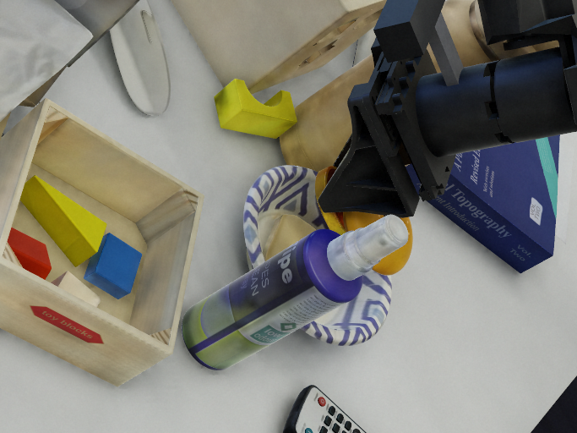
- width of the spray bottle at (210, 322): 5 centimeters.
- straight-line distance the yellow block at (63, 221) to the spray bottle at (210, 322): 12 centimeters.
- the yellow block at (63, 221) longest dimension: 6 centimeters.
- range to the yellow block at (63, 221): 85 centimeters.
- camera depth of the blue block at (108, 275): 86 centimeters.
